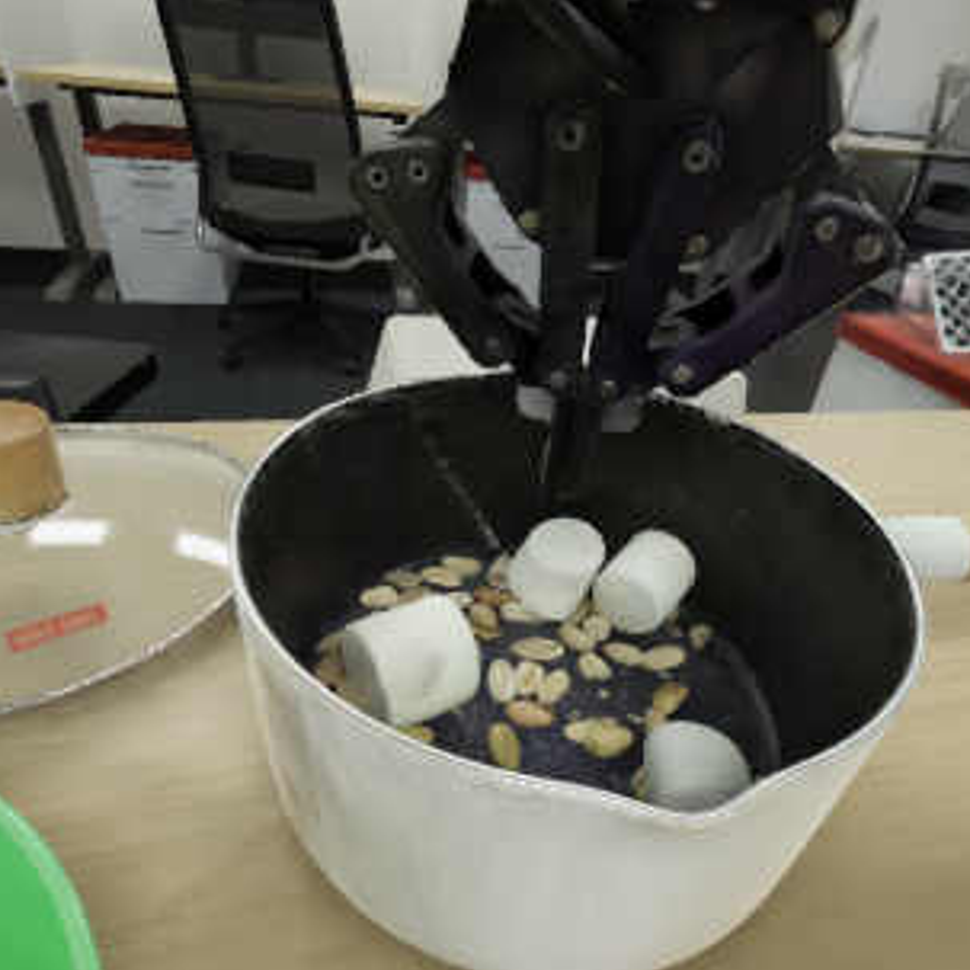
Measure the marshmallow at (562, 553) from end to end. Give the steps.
Physical size ≈ 3.8 cm
Edges: (530, 607), (581, 522)
Size in the image = √((581 - 530)² + (607 - 522)²) = 99 px
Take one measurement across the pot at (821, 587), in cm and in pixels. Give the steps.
Physical size ≈ 13.7 cm
Edges: (718, 940), (785, 442)
Size in the image = √((785 - 718)² + (940 - 442)²) = 502 px
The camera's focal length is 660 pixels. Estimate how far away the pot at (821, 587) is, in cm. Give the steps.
Depth = focal length × physical size / size in the image = 660 × 13.7 / 502 = 18.0 cm
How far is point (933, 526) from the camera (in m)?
0.179
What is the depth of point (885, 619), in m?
0.158
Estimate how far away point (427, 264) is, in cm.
16.0
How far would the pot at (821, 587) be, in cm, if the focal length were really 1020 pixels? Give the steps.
Depth = focal length × physical size / size in the image = 1020 × 13.7 / 502 = 27.8 cm
